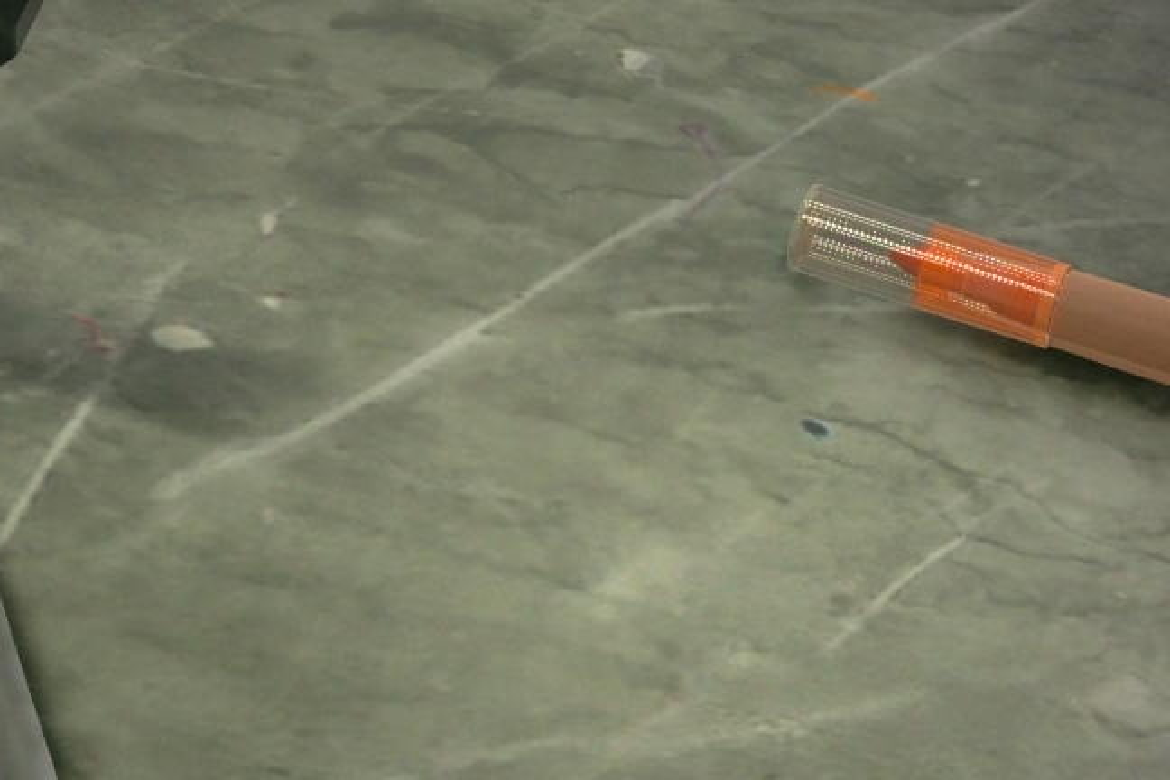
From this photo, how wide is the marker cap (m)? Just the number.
0.013
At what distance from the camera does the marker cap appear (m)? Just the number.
0.725
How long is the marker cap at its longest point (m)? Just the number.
0.039
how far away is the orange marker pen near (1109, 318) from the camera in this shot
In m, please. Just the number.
0.717
